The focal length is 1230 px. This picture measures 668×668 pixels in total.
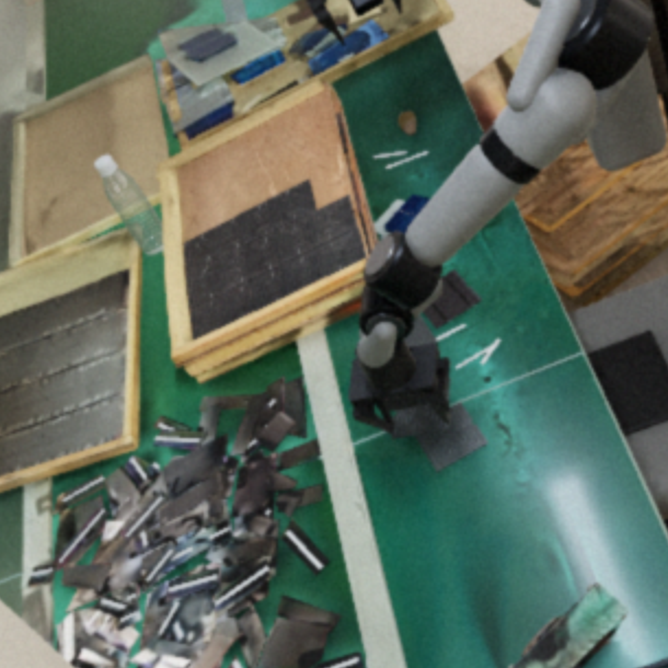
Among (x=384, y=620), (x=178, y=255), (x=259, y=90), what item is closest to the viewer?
(x=384, y=620)

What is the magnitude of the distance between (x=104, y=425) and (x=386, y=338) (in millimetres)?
596

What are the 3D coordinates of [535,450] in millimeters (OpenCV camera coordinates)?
(231, 135, 1438)

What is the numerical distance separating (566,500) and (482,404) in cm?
18.7

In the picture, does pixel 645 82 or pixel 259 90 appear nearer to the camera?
pixel 645 82

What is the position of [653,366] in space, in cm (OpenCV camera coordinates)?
(53.3, 5.9, 213.1)

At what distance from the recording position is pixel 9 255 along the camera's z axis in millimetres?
2136

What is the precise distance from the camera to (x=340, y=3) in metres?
2.27

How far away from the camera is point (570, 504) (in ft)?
4.49

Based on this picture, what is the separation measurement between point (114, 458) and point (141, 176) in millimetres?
638

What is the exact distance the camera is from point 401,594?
4.490 feet

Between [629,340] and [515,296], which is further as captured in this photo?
[629,340]

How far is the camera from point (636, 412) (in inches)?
81.87

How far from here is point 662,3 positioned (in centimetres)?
161.6

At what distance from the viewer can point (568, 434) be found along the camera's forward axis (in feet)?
4.71

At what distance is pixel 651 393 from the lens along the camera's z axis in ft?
6.88

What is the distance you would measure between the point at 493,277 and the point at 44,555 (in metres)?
0.70
